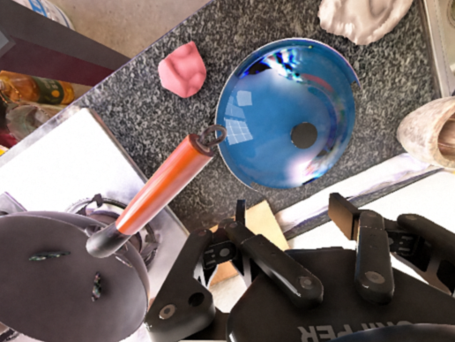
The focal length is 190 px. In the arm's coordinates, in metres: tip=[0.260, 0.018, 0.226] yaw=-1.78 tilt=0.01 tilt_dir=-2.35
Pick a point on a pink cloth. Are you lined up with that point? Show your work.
Pink cloth: at (182, 69)
Where the gripper would land: (261, 151)
Error right in the picture ~ -0.140 m
Error up in the picture ~ 0.164 m
Picture right, in the arm's axes = (cos(yaw), sin(yaw)) = (cos(-1.78), sin(-1.78)) = (-0.208, -0.978)
Picture up, in the arm's axes = (-sin(yaw), cos(yaw)) = (0.978, -0.208)
Move = error right * picture right + error up * picture up = -0.140 * (-0.208, -0.978) + 0.164 * (0.978, -0.208) = (0.190, 0.103) m
Target = tip + move = (0.260, 0.018) + (0.190, 0.103) = (0.450, 0.121) m
Distance to move = sqrt(0.190**2 + 0.103**2) = 0.216 m
Lined up (within 0.02 m)? 0.216 >= 0.02, so no
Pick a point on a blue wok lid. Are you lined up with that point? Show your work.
Blue wok lid: at (275, 109)
Where the gripper would land: (261, 151)
Error right in the picture ~ 0.029 m
Error up in the picture ~ 0.080 m
Picture right, in the arm's axes = (cos(yaw), sin(yaw)) = (cos(-1.78), sin(-1.78)) = (-0.208, -0.978)
Picture up, in the arm's axes = (-sin(yaw), cos(yaw)) = (0.978, -0.208)
Move = error right * picture right + error up * picture up = 0.029 * (-0.208, -0.978) + 0.080 * (0.978, -0.208) = (0.072, -0.045) m
Target = tip + move = (0.260, 0.018) + (0.072, -0.045) = (0.332, -0.027) m
Distance to move = sqrt(0.072**2 + (-0.045)**2) = 0.085 m
Lined up (within 0.02 m)? 0.085 >= 0.02, so no
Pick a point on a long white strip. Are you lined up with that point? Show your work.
Long white strip: at (368, 179)
Where the gripper would land: (261, 151)
Error right in the picture ~ 0.249 m
Error up in the picture ~ -0.092 m
Picture right, in the arm's axes = (cos(yaw), sin(yaw)) = (cos(-1.78), sin(-1.78)) = (-0.208, -0.978)
Picture up, in the arm's axes = (-sin(yaw), cos(yaw)) = (0.978, -0.208)
Move = error right * picture right + error up * picture up = 0.249 * (-0.208, -0.978) + (-0.092) * (0.978, -0.208) = (-0.142, -0.224) m
Target = tip + move = (0.260, 0.018) + (-0.142, -0.224) = (0.118, -0.206) m
Distance to move = sqrt((-0.142)**2 + (-0.224)**2) = 0.265 m
Lined up (within 0.02 m)? 0.265 >= 0.02, so no
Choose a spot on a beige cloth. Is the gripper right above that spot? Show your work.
Beige cloth: at (371, 5)
Where the gripper would land: (261, 151)
Error right in the picture ~ 0.211 m
Error up in the picture ~ 0.236 m
Picture right, in the arm's axes = (cos(yaw), sin(yaw)) = (cos(-1.78), sin(-1.78)) = (-0.208, -0.978)
Picture up, in the arm's axes = (-sin(yaw), cos(yaw)) = (0.978, -0.208)
Move = error right * picture right + error up * picture up = 0.211 * (-0.208, -0.978) + 0.236 * (0.978, -0.208) = (0.187, -0.255) m
Target = tip + move = (0.260, 0.018) + (0.187, -0.255) = (0.447, -0.237) m
Distance to move = sqrt(0.187**2 + (-0.255)**2) = 0.316 m
Lined up (within 0.02 m)? 0.316 >= 0.02, so no
